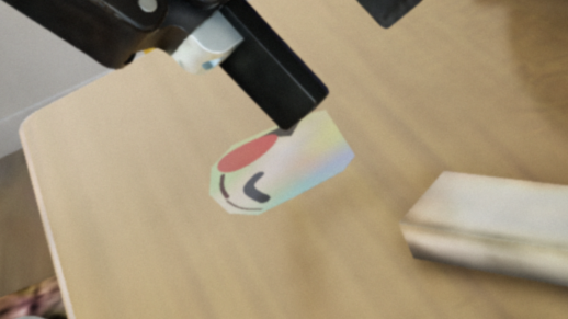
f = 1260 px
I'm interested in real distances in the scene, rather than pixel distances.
> How far apart, point to point, are the point at (465, 23) and the point at (503, 117)?
7.8 cm
> Can you tell how far the whitish block at (487, 228) is from the camera?
35.9 cm
> Between the whitish block at (487, 228) and the point at (202, 276), what's the distance?
10.9 cm
> What's the range from the camera to the point at (542, 37)?
46.6 cm
> please estimate depth for the point at (261, 184)
45.8 cm
